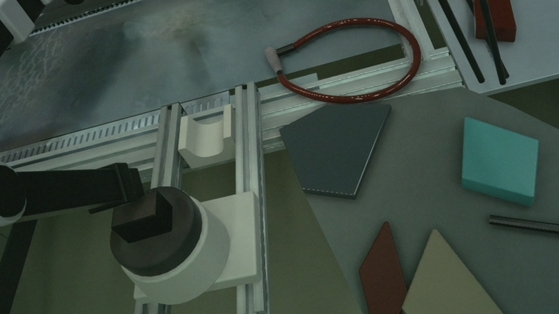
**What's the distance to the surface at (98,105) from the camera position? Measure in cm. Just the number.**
81.2

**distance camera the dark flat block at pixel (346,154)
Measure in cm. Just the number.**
58.0

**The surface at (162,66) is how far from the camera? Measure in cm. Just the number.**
82.4

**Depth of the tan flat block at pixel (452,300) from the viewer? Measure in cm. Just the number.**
43.8

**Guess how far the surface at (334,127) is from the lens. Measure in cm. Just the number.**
61.1

